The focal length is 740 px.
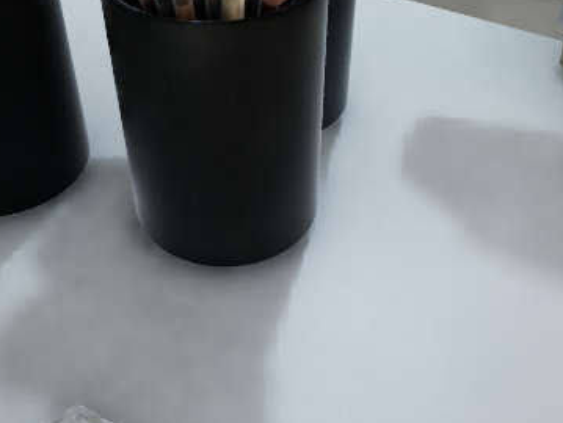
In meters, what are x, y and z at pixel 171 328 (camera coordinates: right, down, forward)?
(-0.039, 0.042, 0.264)

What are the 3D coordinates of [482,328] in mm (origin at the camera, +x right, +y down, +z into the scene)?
(71, 41, 266)

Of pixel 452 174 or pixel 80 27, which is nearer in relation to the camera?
pixel 452 174

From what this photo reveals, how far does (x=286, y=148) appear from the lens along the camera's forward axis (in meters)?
0.253

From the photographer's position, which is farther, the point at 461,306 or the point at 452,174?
the point at 452,174

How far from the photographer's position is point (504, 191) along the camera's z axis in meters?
0.318

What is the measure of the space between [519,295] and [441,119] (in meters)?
0.108

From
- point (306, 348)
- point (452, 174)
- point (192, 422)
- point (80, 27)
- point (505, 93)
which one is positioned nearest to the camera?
point (192, 422)

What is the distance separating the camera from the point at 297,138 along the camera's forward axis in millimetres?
255

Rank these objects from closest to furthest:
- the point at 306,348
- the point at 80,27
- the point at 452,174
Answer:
1. the point at 306,348
2. the point at 452,174
3. the point at 80,27

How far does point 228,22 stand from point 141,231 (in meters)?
0.114

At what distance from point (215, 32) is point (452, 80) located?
0.198 metres

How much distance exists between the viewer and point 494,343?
0.857ft

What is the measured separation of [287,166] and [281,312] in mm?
53

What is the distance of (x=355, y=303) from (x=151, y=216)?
83mm

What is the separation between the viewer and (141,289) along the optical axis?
0.276m

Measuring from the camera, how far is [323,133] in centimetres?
34.6

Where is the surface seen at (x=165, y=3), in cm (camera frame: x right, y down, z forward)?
(-3.4, -6.0, 21.0)

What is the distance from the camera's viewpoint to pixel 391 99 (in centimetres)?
36.6

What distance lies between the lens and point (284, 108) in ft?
0.792

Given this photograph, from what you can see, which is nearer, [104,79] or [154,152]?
[154,152]

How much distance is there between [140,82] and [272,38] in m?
0.046

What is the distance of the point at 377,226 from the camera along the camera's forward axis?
0.302 meters
